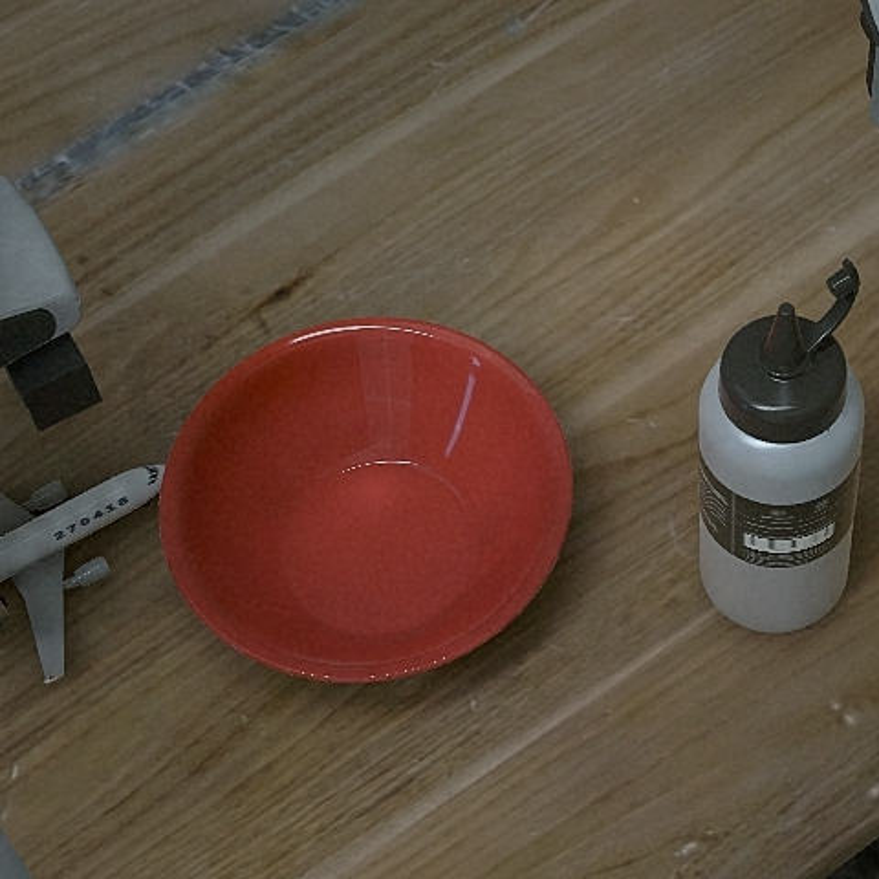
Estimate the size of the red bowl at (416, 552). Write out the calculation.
True size ≈ 16.5 cm
Edge pixels: (159, 499), (573, 499)
Apparent size = 573 - 159 = 414 px
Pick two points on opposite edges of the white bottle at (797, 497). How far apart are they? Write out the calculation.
True size ≈ 6.0 cm
Edge pixels: (697, 493), (856, 500)
Apparent size = sqrt((856 - 697)^2 + (500 - 493)^2) = 159 px
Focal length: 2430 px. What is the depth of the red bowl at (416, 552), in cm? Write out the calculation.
Depth = focal length * true size / apparent size = 2430 * 16.5 / 414 = 96.8 cm
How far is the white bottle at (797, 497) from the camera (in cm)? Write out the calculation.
Depth = focal length * true size / apparent size = 2430 * 6.0 / 159 = 91.7 cm
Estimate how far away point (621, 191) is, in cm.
110.6
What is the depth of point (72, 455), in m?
1.049
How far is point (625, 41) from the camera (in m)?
1.150
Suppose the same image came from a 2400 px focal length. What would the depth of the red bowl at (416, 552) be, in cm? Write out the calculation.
Depth = focal length * true size / apparent size = 2400 * 16.5 / 414 = 95.7 cm
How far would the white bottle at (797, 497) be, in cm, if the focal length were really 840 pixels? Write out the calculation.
Depth = focal length * true size / apparent size = 840 * 6.0 / 159 = 31.7 cm
